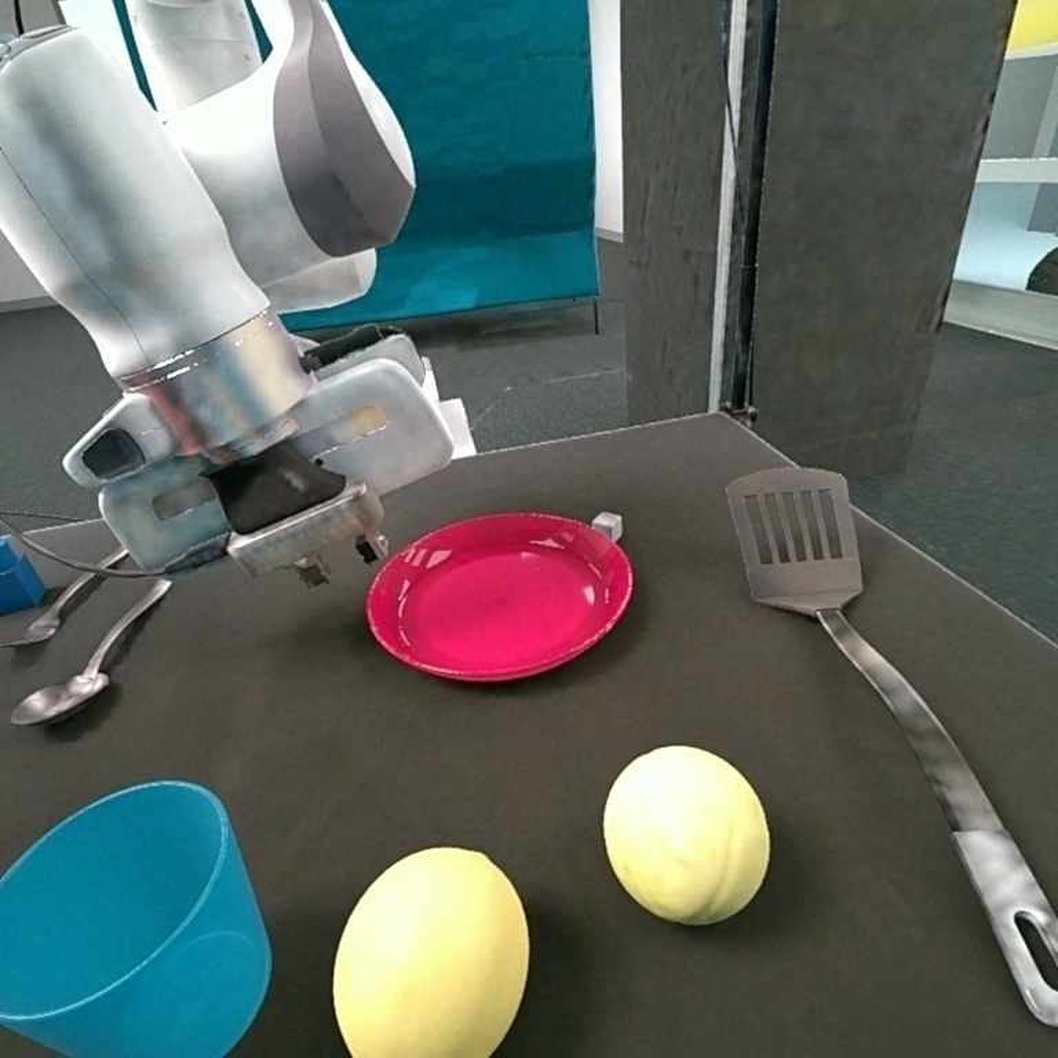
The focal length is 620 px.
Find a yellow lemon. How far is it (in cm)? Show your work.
Pixel: (423, 929)
Endpoints: (337, 953), (527, 953)
Apparent span = 527 - 337 = 190 px
True span ≈ 6.4 cm
Distance from the camera = focal length · true span / apparent span = 620 · 6.4 / 190 = 20.9 cm
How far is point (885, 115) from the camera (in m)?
1.233
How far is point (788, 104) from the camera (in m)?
1.186
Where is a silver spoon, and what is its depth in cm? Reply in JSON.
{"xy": [65, 696], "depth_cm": 40.8}
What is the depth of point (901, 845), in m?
0.272
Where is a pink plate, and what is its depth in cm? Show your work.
Pixel: (459, 617)
Endpoints: (369, 597), (629, 597)
Apparent span = 629 - 369 = 260 px
True span ≈ 18.3 cm
Distance from the camera = focal length · true span / apparent span = 620 · 18.3 / 260 = 43.6 cm
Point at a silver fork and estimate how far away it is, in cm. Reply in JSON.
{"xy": [36, 630], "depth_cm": 47.6}
